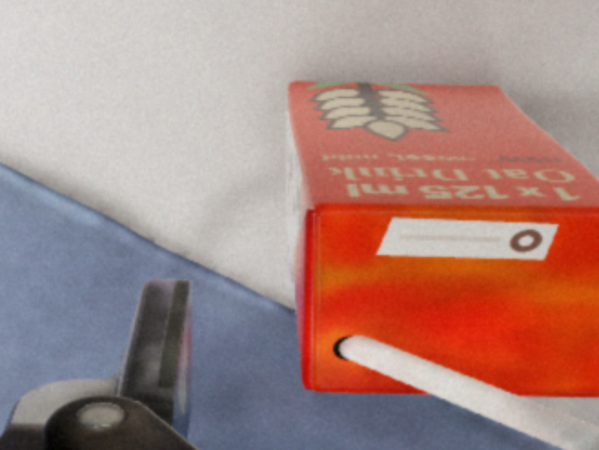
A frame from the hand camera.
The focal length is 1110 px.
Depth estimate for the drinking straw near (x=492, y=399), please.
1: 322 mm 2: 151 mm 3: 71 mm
2
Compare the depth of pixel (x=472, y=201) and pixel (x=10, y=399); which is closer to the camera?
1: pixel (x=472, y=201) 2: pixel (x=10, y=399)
1
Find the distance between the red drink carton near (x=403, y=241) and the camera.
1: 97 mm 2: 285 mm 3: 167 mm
3
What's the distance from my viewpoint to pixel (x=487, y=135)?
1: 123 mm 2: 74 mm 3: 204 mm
3
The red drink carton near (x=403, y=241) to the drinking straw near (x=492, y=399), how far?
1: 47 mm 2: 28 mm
2
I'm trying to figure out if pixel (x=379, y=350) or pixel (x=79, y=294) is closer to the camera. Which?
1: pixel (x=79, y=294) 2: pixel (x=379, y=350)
2
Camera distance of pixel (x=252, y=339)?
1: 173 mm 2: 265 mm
2
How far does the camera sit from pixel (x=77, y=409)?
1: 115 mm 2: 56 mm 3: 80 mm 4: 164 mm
1
